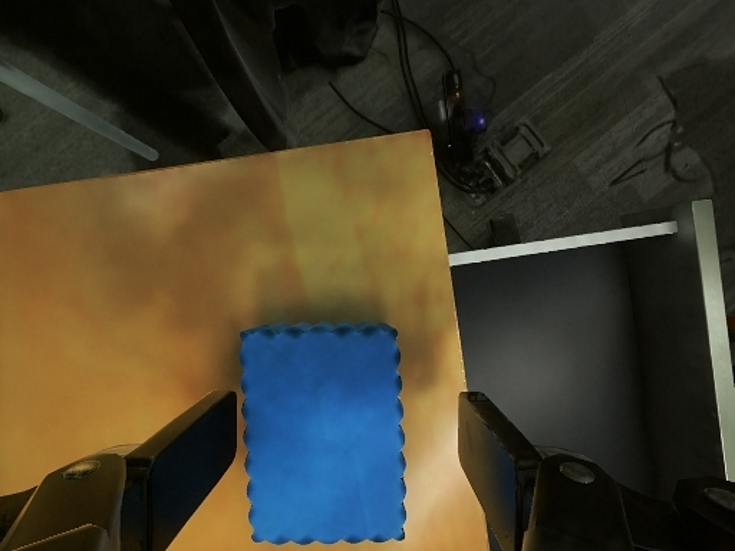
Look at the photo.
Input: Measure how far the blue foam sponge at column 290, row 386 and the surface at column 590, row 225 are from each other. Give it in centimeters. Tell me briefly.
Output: About 117.4 centimetres, straight-line.
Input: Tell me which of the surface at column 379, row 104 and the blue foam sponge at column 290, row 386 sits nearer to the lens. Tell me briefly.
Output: Closer: the blue foam sponge at column 290, row 386
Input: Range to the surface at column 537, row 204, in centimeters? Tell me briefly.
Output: I'd estimate 100.2 centimetres.
